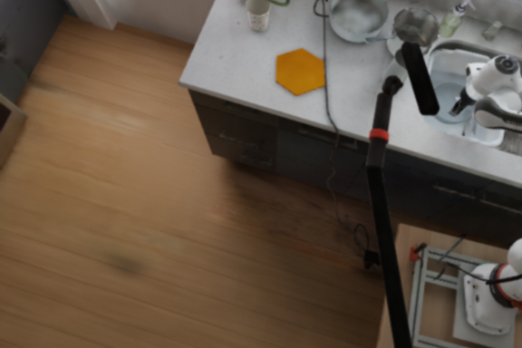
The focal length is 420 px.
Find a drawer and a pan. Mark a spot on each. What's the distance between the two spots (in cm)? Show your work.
Drawer: pixel (231, 124), depth ≈ 178.6 cm
Pan: pixel (358, 8), depth ≈ 163.2 cm
Gap across the image ≈ 67.4 cm
Depth gap = 178.6 - 163.2 = 15.4 cm
Distance = sqrt(gap across the image^2 + depth gap^2) = sqrt(67.4^2 + 15.4^2) = 69.1 cm
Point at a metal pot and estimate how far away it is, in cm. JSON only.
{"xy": [410, 22], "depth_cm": 158.4}
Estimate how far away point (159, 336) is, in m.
2.069
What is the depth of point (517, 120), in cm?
117.7
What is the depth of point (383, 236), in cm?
88.3
